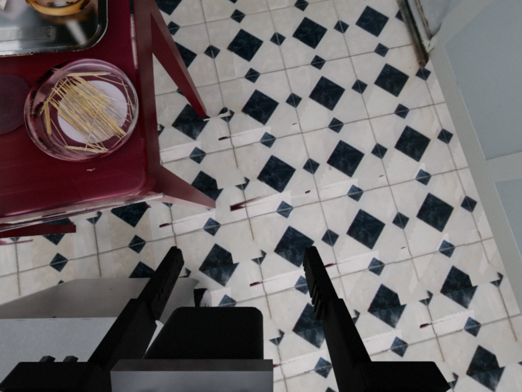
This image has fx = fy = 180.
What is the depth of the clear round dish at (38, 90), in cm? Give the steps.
True size ~ 16.0 cm
Edges: (24, 109), (138, 109)
Apparent size = 138 - 24 = 114 px
Distance from the camera = focal length * true size / apparent size = 180 * 16.0 / 114 = 25.3 cm
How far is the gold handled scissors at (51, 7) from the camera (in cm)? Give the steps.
True size ~ 7.9 cm
Edges: (32, 7), (86, 7)
Apparent size = 86 - 32 = 54 px
Distance from the camera = focal length * true size / apparent size = 180 * 7.9 / 54 = 26.3 cm
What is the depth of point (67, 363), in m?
0.061
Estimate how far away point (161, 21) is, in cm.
41.6
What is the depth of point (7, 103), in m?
0.272
